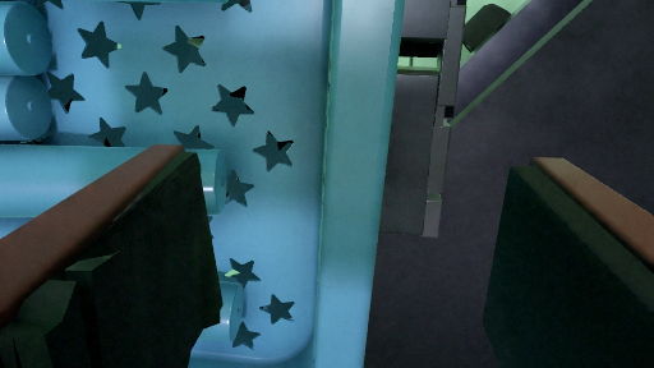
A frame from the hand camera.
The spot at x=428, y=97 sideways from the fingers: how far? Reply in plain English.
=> Approximately 2.4 cm right.
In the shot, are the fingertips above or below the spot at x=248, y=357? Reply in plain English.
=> In the shot, the fingertips are above the spot at x=248, y=357.
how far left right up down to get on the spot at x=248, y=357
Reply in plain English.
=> The move is 3.4 cm left and 8.3 cm down.
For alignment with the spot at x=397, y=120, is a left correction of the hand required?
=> no
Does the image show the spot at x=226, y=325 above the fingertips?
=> No.
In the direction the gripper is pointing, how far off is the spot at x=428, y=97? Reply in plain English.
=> 8.4 cm in the pointing direction.
